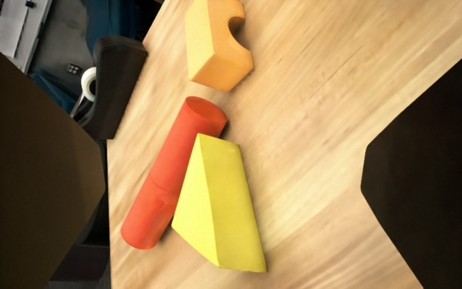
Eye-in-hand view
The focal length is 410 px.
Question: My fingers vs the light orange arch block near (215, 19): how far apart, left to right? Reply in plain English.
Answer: For the light orange arch block near (215, 19): 1.3 centimeters to the left.

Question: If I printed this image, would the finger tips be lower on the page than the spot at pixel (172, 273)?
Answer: No.

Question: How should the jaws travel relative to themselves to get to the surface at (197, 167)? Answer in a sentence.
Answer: You'd move 2.4 centimeters to the left, 8.9 centimeters down and 17.4 centimeters forward.

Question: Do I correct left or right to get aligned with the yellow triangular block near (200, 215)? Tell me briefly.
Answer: Left!

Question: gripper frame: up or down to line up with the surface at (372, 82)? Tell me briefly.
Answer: It's down in the gripper's frame.

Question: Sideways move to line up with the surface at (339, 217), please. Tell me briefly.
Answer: Roughly 6.0 centimeters to the right.

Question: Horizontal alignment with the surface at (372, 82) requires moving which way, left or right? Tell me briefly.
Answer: Right for the surface at (372, 82).

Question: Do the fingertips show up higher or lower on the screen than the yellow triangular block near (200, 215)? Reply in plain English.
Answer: In the picture, the fingertips appear higher than the yellow triangular block near (200, 215).

